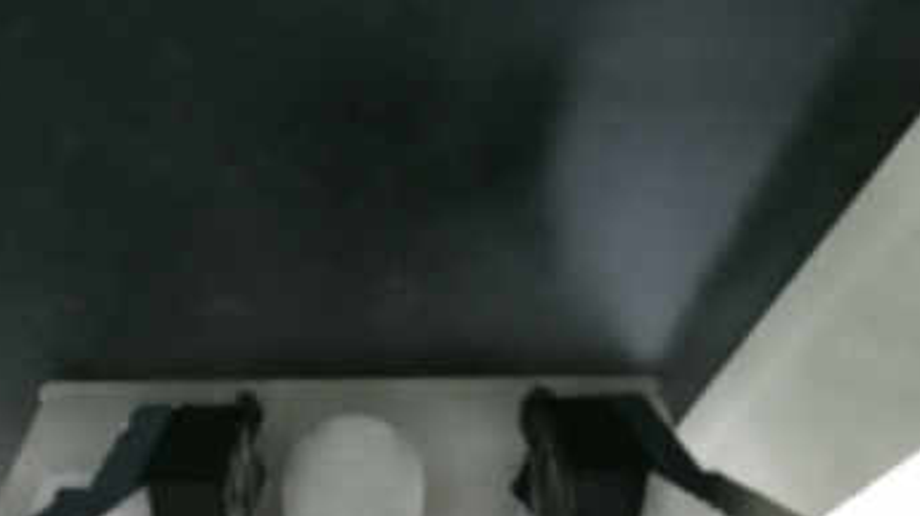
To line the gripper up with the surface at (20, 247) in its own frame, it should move 2.0 in to the left and 1.1 in up.
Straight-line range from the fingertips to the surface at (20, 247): 2.3 in.
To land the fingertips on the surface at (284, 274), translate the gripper 0.6 in to the left, 0.8 in up and 0.4 in forward.
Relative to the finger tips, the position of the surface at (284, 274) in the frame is higher.
